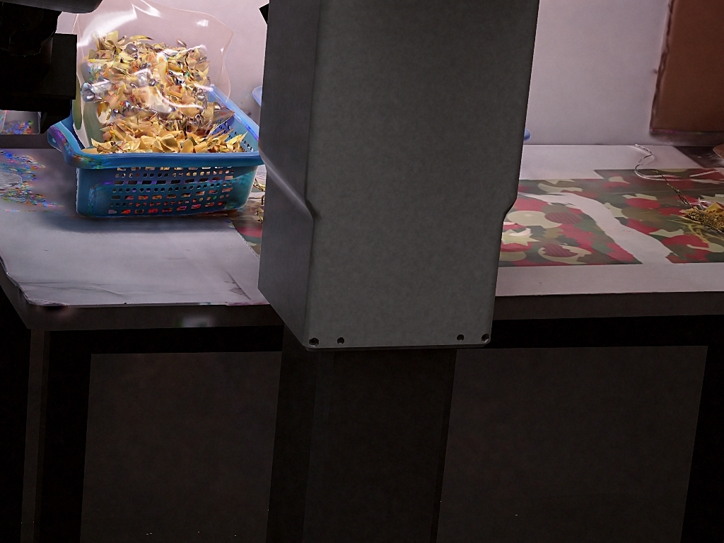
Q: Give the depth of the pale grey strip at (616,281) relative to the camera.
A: 253 centimeters
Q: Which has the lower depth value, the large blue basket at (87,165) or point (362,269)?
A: point (362,269)
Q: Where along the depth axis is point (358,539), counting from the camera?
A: 221 centimeters
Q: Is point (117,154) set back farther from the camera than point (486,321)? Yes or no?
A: yes
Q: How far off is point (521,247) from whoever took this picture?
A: 260 centimeters
